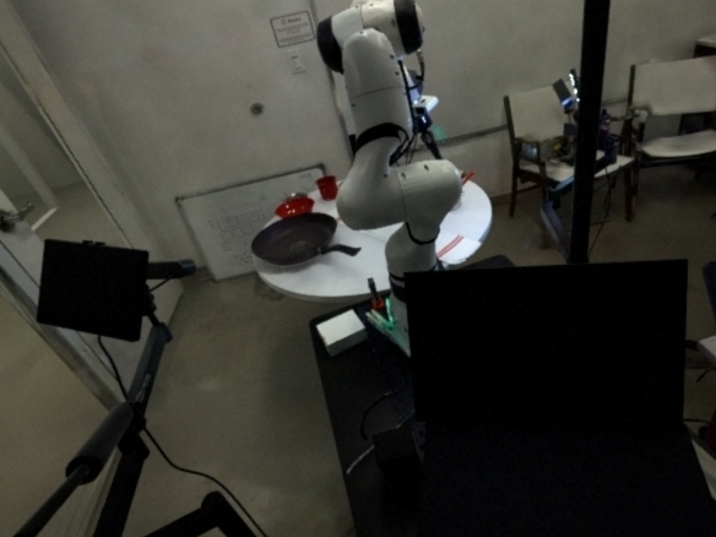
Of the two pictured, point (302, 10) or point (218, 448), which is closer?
point (218, 448)

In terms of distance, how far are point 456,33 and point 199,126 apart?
1.51m

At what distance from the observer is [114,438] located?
51.7 cm

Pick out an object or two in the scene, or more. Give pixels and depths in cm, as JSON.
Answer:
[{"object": "black frying pan", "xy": [305, 243], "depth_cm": 160.7}]

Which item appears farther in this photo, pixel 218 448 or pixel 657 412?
pixel 218 448

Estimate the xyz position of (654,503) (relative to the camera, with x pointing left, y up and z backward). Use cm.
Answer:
(-39.7, -31.3, -53.5)

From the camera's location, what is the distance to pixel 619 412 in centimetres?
60.6

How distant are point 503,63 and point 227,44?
1512mm

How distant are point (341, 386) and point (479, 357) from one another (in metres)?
0.41

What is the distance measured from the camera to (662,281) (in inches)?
21.91

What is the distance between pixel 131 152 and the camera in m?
2.52

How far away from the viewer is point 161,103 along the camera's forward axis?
2.39 metres

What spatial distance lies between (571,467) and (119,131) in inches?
103.73

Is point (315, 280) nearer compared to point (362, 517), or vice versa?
point (362, 517)

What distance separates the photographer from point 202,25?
2215 mm

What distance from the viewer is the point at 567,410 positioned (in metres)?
0.63

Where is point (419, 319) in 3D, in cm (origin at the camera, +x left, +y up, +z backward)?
(-10.2, -8.1, -67.3)

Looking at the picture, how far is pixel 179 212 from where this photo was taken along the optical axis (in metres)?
2.73
